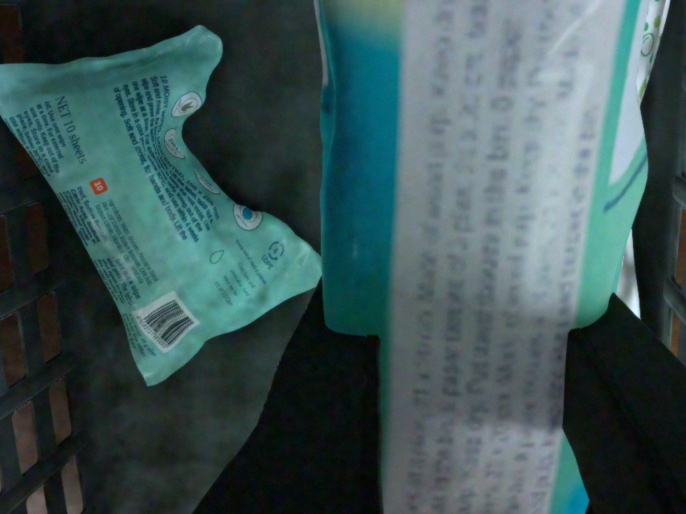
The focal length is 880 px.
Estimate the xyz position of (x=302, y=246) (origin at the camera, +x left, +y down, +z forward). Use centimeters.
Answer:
(1.5, -0.4, 33.1)

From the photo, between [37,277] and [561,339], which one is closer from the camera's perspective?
[561,339]

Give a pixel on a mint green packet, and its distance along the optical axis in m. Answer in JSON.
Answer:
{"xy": [205, 262], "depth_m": 0.305}

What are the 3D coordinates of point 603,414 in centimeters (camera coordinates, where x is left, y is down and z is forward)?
(-1.9, 1.2, 6.5)

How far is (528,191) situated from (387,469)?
28 mm

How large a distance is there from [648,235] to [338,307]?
262mm

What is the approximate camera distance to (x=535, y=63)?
63 mm

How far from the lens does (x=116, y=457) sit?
1.254 ft

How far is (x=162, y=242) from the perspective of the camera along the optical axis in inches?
11.66

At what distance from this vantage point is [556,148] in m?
0.07

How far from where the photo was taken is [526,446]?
7.7 cm

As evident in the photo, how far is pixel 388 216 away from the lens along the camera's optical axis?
6.9 cm

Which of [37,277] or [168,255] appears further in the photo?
[37,277]

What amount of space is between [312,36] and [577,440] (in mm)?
265

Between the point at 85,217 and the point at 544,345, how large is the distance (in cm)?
24.3

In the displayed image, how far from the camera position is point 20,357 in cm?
41.2

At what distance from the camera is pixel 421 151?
67 mm

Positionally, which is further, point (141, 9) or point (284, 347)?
point (284, 347)
